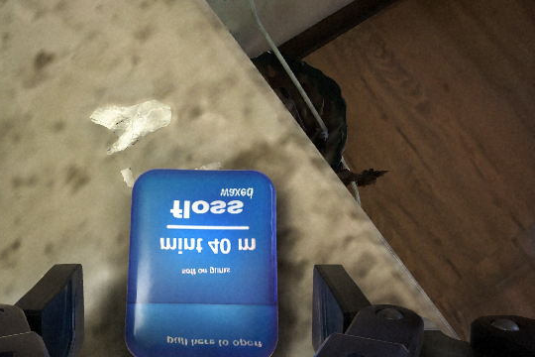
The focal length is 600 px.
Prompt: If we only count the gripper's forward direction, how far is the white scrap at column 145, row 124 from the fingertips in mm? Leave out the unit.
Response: 32

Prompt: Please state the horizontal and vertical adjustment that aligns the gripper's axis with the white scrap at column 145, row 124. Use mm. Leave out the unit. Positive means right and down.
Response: (-17, -44)

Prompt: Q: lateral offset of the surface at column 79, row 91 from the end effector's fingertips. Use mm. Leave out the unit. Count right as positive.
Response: -39

